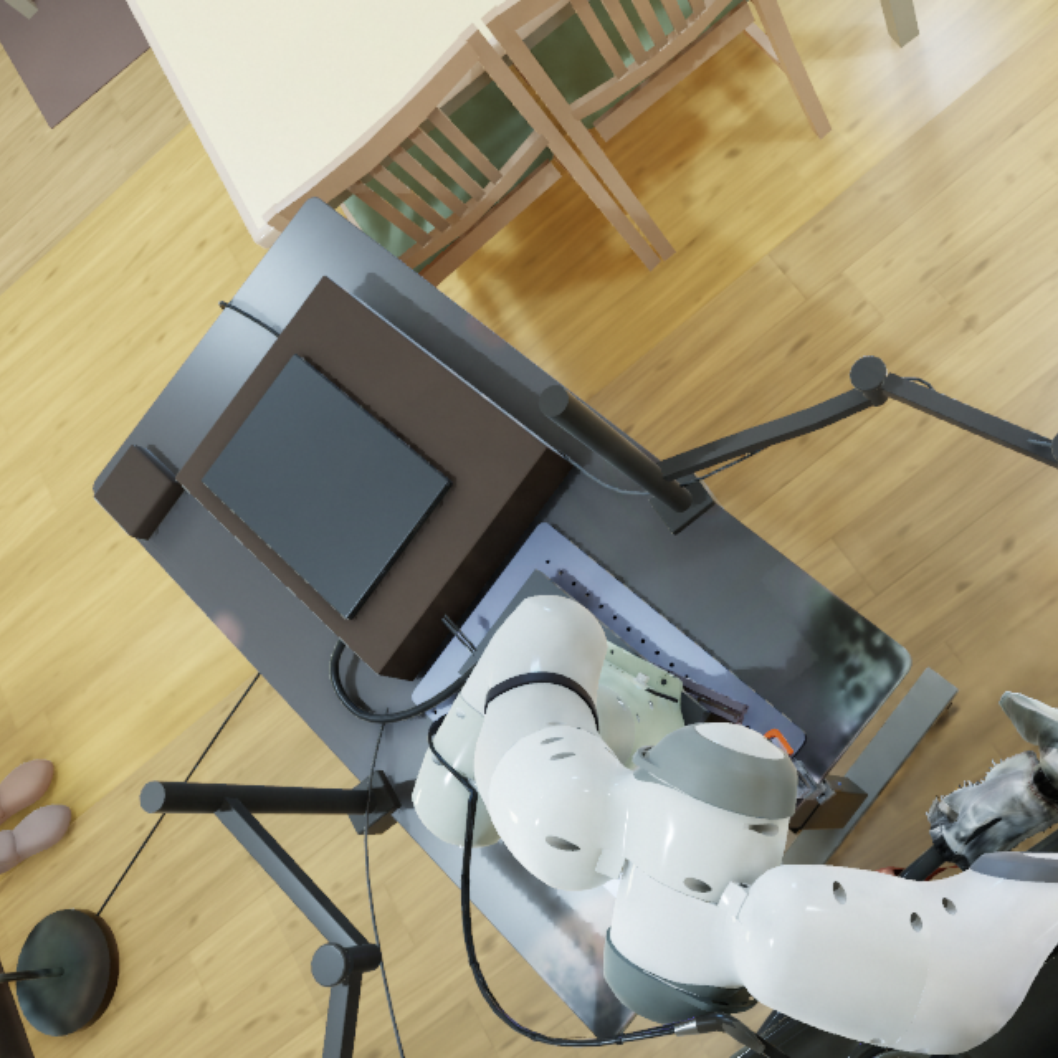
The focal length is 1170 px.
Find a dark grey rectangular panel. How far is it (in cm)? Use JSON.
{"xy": [293, 458], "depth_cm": 163.3}
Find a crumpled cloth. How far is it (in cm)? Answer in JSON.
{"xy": [1005, 786], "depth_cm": 132.7}
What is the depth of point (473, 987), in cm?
241.1
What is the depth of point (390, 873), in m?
2.534
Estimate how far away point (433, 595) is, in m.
1.527
